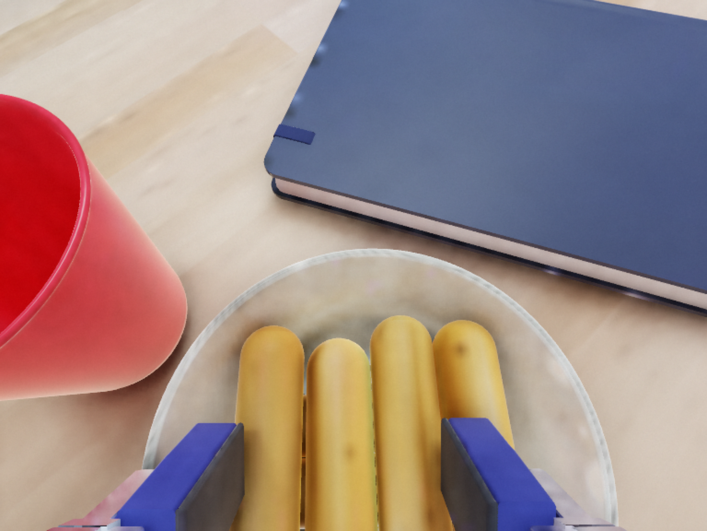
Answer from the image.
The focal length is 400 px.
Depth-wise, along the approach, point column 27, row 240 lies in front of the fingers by 4.2 cm.
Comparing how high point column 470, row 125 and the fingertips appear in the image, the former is higher.
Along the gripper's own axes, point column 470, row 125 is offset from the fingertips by 5.3 cm right, 10.5 cm up and 7.4 cm forward.
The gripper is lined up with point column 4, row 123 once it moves 9.0 cm left and 8.5 cm up.
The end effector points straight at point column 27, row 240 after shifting 11.2 cm left and 5.5 cm up.
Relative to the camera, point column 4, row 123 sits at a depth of 10.5 cm.
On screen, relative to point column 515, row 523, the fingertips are higher.
